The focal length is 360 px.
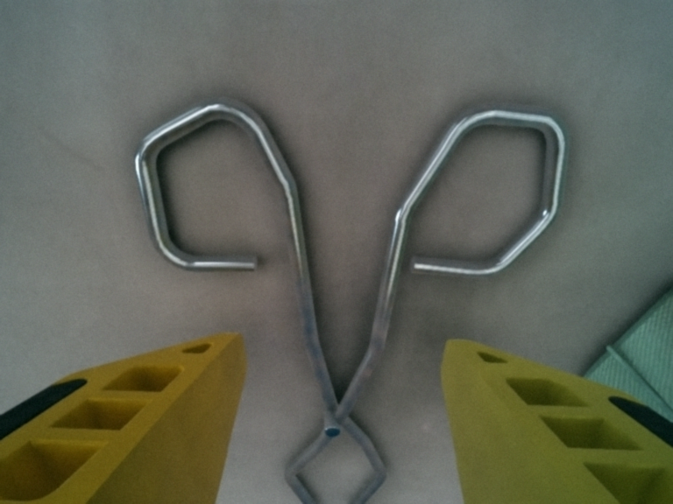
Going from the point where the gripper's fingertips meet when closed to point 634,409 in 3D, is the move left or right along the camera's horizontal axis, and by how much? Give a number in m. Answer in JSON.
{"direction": "right", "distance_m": 0.049}

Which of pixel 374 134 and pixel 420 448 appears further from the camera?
pixel 420 448

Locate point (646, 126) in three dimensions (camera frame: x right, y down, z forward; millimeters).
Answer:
(78, -32, 90)

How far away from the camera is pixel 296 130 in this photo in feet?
0.289

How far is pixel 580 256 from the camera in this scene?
109 millimetres

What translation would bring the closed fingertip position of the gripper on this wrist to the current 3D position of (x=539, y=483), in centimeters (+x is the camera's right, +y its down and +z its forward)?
(2.7, 0.6, -4.6)

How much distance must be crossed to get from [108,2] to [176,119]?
0.025 m

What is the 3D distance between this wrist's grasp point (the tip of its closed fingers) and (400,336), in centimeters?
3.3

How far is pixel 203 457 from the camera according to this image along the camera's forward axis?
7.4 cm

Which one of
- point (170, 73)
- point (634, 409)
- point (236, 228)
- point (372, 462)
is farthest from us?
point (372, 462)

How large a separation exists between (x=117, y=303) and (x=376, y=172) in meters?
0.090

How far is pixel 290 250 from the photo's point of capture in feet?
0.327

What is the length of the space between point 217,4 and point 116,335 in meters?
0.104

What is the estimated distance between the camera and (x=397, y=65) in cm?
8.2

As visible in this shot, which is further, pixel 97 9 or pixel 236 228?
pixel 236 228

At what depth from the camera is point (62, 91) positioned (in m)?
0.082

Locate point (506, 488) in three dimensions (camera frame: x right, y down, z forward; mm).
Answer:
(29, 40, 61)

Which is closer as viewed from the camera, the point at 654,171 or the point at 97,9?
the point at 97,9

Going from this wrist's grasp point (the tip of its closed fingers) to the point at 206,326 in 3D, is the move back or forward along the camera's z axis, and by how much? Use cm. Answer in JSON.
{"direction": "forward", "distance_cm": 2.2}

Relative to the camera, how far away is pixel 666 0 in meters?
0.077

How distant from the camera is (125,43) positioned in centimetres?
7.8

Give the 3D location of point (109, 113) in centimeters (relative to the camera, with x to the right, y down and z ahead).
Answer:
(-5.4, -3.3, 8.5)

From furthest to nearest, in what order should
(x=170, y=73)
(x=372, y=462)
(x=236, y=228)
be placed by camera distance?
(x=372, y=462) > (x=236, y=228) > (x=170, y=73)

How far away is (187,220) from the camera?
9.9 cm

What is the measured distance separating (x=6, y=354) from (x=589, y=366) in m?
0.208

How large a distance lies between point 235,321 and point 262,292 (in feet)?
0.051
